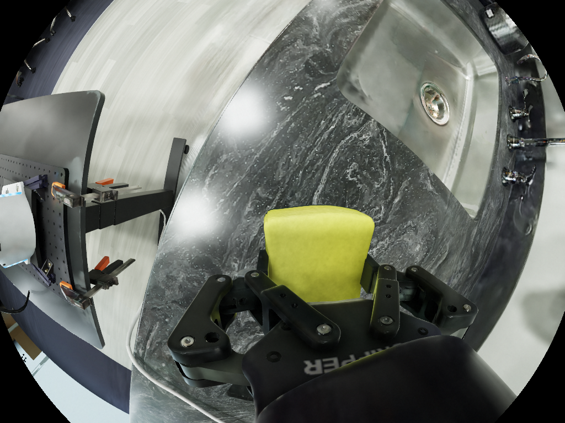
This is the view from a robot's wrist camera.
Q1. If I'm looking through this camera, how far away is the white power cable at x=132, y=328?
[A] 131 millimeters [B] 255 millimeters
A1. B

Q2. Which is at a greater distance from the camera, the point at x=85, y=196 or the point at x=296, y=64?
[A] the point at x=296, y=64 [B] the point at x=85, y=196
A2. B

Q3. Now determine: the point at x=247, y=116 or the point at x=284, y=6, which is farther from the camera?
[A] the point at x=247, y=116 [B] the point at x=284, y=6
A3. B

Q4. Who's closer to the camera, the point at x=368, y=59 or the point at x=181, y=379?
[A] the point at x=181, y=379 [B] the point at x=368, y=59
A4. A

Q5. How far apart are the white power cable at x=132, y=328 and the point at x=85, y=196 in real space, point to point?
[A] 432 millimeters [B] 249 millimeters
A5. B

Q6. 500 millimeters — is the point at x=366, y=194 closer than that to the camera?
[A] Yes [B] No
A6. A

